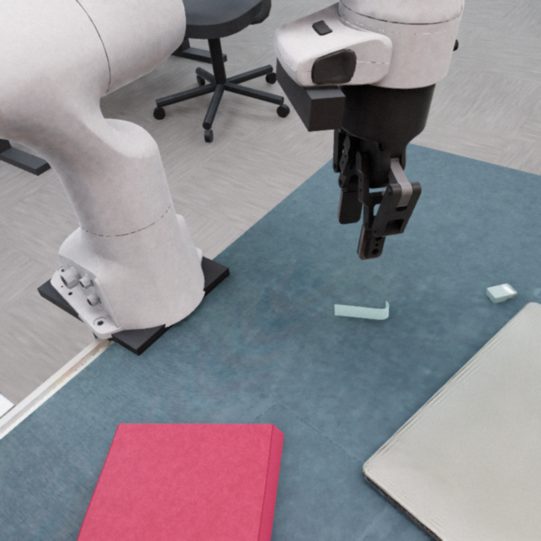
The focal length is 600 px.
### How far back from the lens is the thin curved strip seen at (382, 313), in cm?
Looks like 71.3 centimetres.

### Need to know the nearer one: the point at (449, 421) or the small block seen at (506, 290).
Going with the point at (449, 421).

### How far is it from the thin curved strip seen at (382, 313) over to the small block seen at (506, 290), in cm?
Roughly 15.4 centimetres.

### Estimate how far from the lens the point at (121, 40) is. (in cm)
54.9 centimetres or so.

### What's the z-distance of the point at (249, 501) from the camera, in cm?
Roughly 54.1 centimetres.

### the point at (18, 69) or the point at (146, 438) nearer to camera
That would be the point at (18, 69).

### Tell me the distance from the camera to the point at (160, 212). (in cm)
Somewhere near 67.2 centimetres.

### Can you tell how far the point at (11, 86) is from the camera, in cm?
It's roughly 49.2 centimetres from the lens.

